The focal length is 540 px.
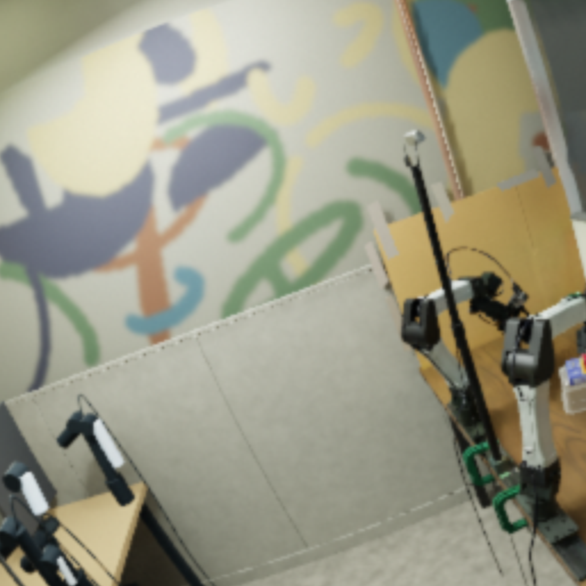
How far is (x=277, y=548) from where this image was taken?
2306mm

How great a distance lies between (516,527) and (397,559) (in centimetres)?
107.6

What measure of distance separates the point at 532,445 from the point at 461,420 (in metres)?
0.530

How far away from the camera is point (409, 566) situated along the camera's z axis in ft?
6.735

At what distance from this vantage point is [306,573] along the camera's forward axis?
2.267 m

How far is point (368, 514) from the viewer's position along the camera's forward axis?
227.6 cm

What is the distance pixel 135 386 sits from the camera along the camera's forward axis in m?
2.104

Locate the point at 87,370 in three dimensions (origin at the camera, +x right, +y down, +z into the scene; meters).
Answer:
(-0.844, 0.315, 2.090)

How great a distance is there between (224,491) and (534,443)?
1555 mm

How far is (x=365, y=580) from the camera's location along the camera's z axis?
6.829 ft

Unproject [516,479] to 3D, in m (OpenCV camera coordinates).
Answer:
(0.545, 0.494, 1.242)

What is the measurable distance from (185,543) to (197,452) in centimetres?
50.5

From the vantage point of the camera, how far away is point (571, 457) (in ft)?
4.035

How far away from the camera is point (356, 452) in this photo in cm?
219.8

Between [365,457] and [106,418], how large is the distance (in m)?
1.095

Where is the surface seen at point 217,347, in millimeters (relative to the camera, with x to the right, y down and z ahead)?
(-294, 209, 2073)

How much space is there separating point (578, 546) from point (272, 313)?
1.365 meters

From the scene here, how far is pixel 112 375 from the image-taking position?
2.091 meters
